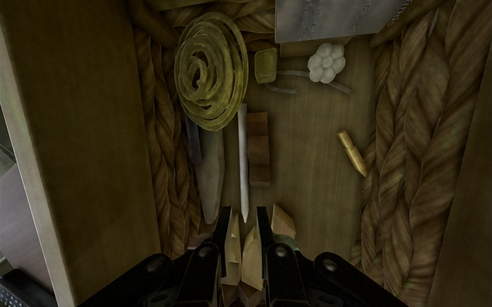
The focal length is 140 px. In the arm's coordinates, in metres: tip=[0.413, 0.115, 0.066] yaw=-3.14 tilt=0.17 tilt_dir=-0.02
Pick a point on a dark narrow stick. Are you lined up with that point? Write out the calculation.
Dark narrow stick: pixel (195, 154)
Where the gripper would land: (253, 189)
Error right in the picture ≈ -0.052 m
Error up in the picture ≈ 0.043 m
Picture right, in the arm's axes = (cos(yaw), sin(yaw)) = (cos(-3.14), sin(-3.14)) = (-1.000, -0.002)
Picture up, in the arm's axes = (-sin(yaw), cos(yaw)) = (0.002, -1.000)
Move = error right × picture right + error up × picture up = -0.052 × (-1.000, -0.002) + 0.043 × (0.002, -1.000) = (0.052, -0.043) m
New position = tip + move = (0.413, 0.115) + (0.052, -0.043) = (0.465, 0.072) m
Distance to move = √(0.052² + (-0.043)²) = 0.067 m
Lined up (within 0.02 m)? 0.067 ≥ 0.02, so no
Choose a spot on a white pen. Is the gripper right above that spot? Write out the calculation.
White pen: pixel (245, 208)
Where the gripper would land: (253, 189)
Error right in the picture ≈ -0.007 m
Error up in the picture ≈ -0.019 m
Picture right, in the arm's axes = (cos(yaw), sin(yaw)) = (cos(-3.14), sin(-3.14)) = (-1.000, -0.002)
Picture up, in the arm's axes = (-sin(yaw), cos(yaw)) = (0.002, -1.000)
Move = error right × picture right + error up × picture up = -0.007 × (-1.000, -0.002) + (-0.019) × (0.002, -1.000) = (0.007, 0.019) m
New position = tip + move = (0.413, 0.115) + (0.007, 0.019) = (0.420, 0.134) m
Distance to move = √(0.007² + 0.019²) = 0.02025 m
Lined up (within 0.02 m)? 0.02025 ≥ 0.02, so no
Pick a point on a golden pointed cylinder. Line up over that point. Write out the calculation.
Golden pointed cylinder: pixel (346, 140)
Where the gripper would land: (253, 189)
Error right in the picture ≈ 0.084 m
Error up in the picture ≈ 0.056 m
Picture right, in the arm's axes = (cos(yaw), sin(yaw)) = (cos(-3.14), sin(-3.14)) = (-1.000, -0.002)
Picture up, in the arm's axes = (-sin(yaw), cos(yaw)) = (0.002, -1.000)
Move = error right × picture right + error up × picture up = 0.084 × (-1.000, -0.002) + 0.056 × (0.002, -1.000) = (-0.084, -0.056) m
New position = tip + move = (0.413, 0.115) + (-0.084, -0.056) = (0.329, 0.059) m
Distance to move = √((-0.084)² + (-0.056)²) = 0.101 m
Lined up before the move (within 0.02 m)? 0.101 ≥ 0.02, so no
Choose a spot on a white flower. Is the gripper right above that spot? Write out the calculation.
White flower: pixel (334, 62)
Where the gripper would land: (253, 189)
Error right in the picture ≈ 0.064 m
Error up in the picture ≈ 0.117 m
Picture right, in the arm's axes = (cos(yaw), sin(yaw)) = (cos(-3.14), sin(-3.14)) = (-1.000, -0.002)
Picture up, in the arm's axes = (-sin(yaw), cos(yaw)) = (0.002, -1.000)
Move = error right × picture right + error up × picture up = 0.064 × (-1.000, -0.002) + 0.117 × (0.002, -1.000) = (-0.064, -0.117) m
New position = tip + move = (0.413, 0.115) + (-0.064, -0.117) = (0.349, -0.002) m
Distance to move = √((-0.064)² + (-0.117)²) = 0.133 m
Lined up (within 0.02 m)? 0.133 ≥ 0.02, so no
